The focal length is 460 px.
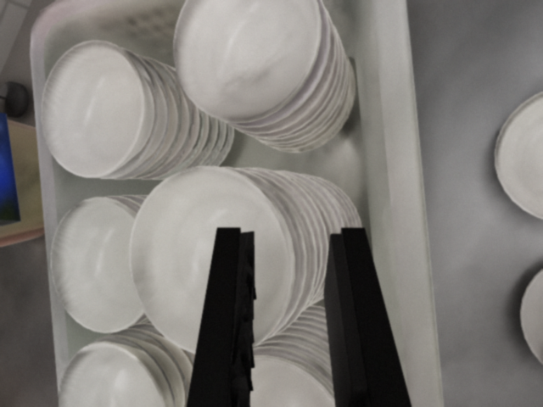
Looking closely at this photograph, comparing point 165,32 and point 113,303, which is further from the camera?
point 165,32

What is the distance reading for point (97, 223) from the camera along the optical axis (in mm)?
271

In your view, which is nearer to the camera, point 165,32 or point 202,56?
point 202,56

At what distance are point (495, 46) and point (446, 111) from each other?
4.7 cm

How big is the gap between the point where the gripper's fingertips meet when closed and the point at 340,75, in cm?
12.8

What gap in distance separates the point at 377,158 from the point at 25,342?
401 mm

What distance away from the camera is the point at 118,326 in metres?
0.247

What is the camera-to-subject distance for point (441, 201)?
296mm

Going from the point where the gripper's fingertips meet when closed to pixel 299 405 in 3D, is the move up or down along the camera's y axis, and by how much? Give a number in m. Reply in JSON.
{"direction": "down", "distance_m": 0.077}

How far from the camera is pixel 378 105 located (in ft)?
0.719

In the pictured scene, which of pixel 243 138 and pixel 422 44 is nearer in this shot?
pixel 422 44

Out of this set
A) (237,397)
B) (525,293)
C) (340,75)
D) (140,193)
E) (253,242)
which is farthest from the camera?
(140,193)

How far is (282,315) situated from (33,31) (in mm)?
255

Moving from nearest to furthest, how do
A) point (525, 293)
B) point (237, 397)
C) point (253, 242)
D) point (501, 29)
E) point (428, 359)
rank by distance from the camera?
point (237, 397)
point (253, 242)
point (428, 359)
point (525, 293)
point (501, 29)

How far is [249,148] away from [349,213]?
0.406ft

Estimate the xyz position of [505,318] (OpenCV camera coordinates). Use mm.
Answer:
(143, 70, 283)

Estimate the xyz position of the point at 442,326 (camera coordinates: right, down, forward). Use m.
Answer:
(0.110, 0.080, 0.298)

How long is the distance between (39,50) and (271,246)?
0.217 meters

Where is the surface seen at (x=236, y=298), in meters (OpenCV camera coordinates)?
(-0.008, 0.022, 0.108)

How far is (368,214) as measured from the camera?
312 mm

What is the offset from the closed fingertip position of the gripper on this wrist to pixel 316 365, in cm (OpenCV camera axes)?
(1.4, 5.2, 6.4)

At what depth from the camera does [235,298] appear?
10.9cm

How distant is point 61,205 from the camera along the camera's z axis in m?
0.297

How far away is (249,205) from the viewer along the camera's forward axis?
19.1 centimetres

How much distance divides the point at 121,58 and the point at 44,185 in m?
0.105

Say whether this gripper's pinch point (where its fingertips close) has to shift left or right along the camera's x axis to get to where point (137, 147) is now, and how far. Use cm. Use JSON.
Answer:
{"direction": "left", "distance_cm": 7.6}

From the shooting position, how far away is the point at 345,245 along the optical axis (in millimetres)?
122
